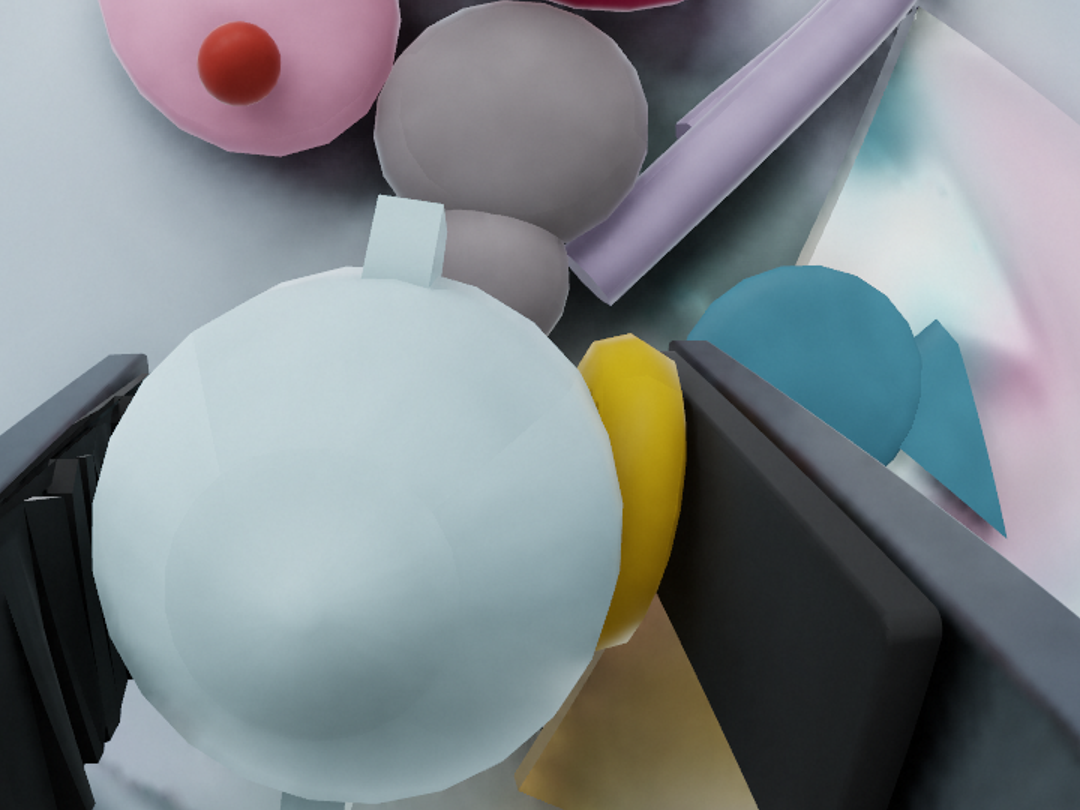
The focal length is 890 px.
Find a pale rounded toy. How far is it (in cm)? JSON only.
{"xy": [437, 578], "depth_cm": 3.4}
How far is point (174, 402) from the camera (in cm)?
4.3
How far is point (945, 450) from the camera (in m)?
0.110
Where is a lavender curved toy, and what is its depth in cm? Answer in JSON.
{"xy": [821, 48], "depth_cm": 10.5}
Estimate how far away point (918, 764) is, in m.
0.036
